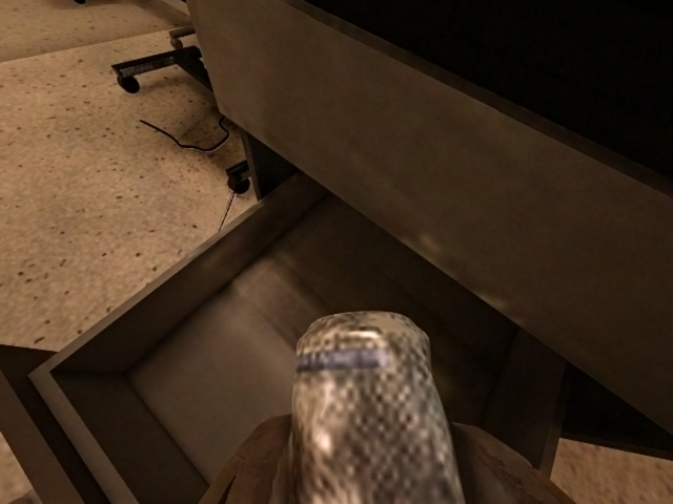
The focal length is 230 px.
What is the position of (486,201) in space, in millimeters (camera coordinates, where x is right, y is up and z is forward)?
(95, 32, 148)

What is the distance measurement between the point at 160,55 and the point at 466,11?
42.86 inches

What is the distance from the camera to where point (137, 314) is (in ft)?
0.990

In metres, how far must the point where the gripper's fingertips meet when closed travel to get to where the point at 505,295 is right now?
0.164

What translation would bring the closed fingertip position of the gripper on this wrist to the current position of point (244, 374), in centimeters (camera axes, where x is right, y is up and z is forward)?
(-15.7, -12.2, 28.5)

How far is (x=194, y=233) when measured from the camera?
65.5 cm

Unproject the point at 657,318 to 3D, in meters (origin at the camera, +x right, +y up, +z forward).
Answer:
(0.178, -0.037, 0.130)

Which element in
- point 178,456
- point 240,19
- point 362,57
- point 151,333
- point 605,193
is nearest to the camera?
point 605,193

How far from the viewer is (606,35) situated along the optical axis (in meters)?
0.404

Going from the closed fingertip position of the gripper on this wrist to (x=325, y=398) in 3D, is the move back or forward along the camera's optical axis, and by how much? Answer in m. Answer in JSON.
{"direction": "back", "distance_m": 0.019}

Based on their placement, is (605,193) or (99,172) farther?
(99,172)

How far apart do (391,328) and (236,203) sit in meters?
0.749

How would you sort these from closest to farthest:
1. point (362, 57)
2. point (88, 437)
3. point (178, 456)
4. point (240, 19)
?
1. point (362, 57)
2. point (240, 19)
3. point (88, 437)
4. point (178, 456)

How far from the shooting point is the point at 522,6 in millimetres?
441

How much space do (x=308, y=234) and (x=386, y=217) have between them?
12.37 inches

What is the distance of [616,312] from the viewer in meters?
0.142

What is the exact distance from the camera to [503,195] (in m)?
0.140

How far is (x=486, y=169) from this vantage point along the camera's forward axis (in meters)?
0.136

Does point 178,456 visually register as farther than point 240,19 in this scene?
Yes

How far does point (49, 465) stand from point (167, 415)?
5.64 inches

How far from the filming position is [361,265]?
49.1 cm

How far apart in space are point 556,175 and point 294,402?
157 millimetres

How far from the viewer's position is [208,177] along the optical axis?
760 mm

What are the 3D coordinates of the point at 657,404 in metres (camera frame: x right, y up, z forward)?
(0.225, -0.107, 0.164)

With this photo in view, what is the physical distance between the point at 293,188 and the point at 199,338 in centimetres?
30.4

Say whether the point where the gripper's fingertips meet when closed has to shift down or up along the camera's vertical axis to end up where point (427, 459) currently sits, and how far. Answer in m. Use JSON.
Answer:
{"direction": "up", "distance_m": 0.018}
